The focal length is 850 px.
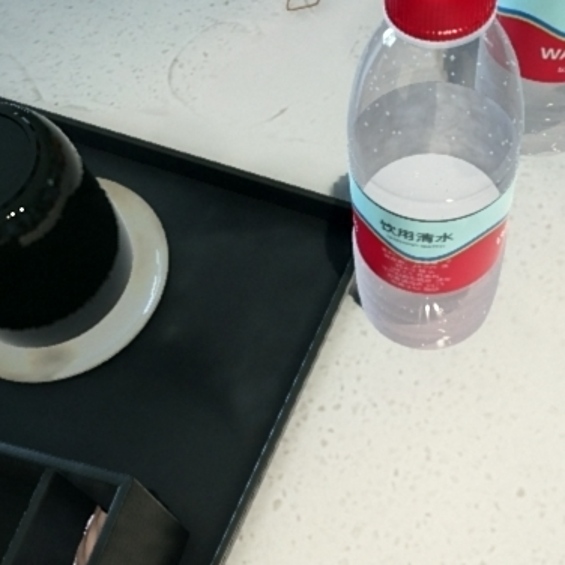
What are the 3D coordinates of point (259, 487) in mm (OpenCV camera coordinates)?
(-10, 89, 371)

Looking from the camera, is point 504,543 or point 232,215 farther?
point 232,215

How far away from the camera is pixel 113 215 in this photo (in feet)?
1.30

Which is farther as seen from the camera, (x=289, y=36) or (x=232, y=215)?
(x=289, y=36)

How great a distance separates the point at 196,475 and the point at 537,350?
0.537 ft

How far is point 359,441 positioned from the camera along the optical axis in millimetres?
380

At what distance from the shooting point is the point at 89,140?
467 mm

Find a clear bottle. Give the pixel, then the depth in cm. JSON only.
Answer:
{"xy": [448, 187], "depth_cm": 27.8}

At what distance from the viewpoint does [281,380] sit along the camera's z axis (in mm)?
393

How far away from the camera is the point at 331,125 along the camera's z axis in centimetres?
46.4

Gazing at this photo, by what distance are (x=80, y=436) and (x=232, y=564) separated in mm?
92

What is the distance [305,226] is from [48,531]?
19.4cm

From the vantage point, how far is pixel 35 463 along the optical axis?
12.11 inches

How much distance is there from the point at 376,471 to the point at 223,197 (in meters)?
0.16

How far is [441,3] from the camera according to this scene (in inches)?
8.93

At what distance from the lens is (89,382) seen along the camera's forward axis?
40.5 cm

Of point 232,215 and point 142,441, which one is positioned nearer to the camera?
point 142,441

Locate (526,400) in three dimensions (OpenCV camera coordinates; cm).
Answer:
(10.8, 5.2, 37.9)
